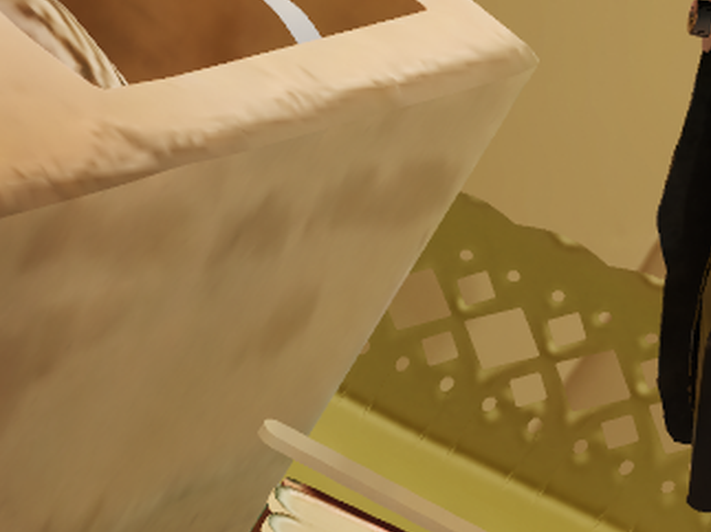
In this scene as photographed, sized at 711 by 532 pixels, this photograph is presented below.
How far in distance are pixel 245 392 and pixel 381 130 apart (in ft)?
0.198

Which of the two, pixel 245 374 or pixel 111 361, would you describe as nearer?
pixel 111 361

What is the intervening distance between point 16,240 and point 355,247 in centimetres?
13.3

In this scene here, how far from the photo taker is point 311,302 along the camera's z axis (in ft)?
2.401

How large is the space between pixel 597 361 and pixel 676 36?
0.374 feet

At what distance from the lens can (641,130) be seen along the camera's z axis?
1.144m

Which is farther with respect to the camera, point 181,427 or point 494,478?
point 494,478

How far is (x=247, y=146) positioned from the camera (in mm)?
653

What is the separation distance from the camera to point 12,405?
645mm

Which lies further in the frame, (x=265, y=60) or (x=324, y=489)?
(x=324, y=489)

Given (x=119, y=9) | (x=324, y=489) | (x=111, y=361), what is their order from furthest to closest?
(x=324, y=489) > (x=119, y=9) > (x=111, y=361)

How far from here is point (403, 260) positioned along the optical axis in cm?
76.1

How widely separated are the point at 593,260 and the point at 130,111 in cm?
39.3

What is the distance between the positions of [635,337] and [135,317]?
0.379 metres

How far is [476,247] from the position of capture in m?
1.019

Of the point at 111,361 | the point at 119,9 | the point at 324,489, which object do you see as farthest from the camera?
the point at 324,489

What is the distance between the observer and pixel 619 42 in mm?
1115

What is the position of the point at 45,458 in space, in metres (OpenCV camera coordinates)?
(-0.048, 0.030, 0.671)

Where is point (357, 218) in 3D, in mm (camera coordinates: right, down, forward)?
(0, -8, 722)

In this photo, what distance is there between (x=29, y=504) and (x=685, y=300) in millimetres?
109

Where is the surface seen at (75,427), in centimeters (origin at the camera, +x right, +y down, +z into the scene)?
(-4.3, 2.5, 67.3)

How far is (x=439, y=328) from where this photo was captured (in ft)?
3.368

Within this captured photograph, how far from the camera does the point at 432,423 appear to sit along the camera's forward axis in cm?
103.6
